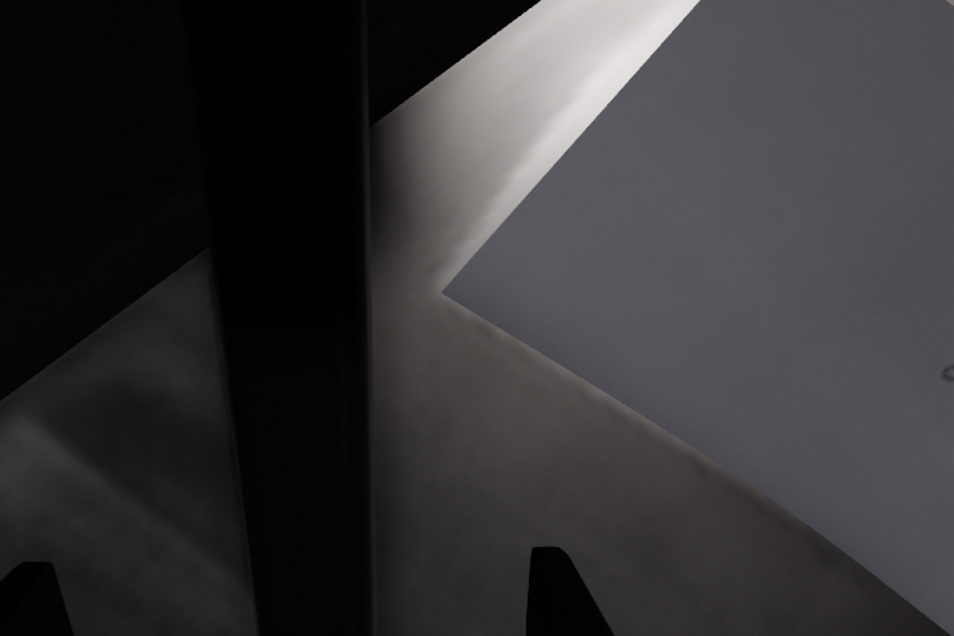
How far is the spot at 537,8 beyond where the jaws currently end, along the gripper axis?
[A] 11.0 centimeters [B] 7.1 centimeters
B
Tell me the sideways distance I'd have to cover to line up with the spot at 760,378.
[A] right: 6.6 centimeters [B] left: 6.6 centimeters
A
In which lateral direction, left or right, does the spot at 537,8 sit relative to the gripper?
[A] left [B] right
B
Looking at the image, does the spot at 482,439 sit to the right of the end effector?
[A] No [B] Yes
B
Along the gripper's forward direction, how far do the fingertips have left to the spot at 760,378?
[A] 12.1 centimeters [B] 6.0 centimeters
B
